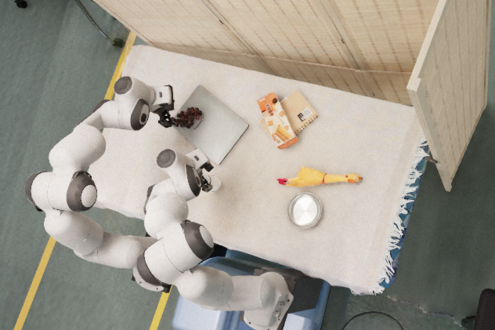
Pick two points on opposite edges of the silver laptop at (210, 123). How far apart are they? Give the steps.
Real size ≈ 20.6 cm
Opposite edges: (193, 144), (225, 105)
Apparent size = √((225 - 193)² + (144 - 105)²) = 50 px
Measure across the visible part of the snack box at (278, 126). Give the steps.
Real size ≈ 22.3 cm
Opposite edges: (263, 96), (289, 146)
Apparent size = √((289 - 263)² + (146 - 96)²) = 56 px
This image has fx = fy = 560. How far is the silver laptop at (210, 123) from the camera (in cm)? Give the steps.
Depth = focal length · real size / apparent size = 560 · 20.6 / 50 = 230.7 cm
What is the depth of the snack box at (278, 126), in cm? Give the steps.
Depth = focal length · real size / apparent size = 560 · 22.3 / 56 = 223.0 cm
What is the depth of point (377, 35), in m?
2.017
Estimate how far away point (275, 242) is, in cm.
214.9
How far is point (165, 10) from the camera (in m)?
2.106
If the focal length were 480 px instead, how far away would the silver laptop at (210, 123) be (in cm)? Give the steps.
Depth = focal length · real size / apparent size = 480 · 20.6 / 50 = 197.8 cm
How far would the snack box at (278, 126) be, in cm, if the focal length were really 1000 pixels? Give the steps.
Depth = focal length · real size / apparent size = 1000 · 22.3 / 56 = 398.2 cm
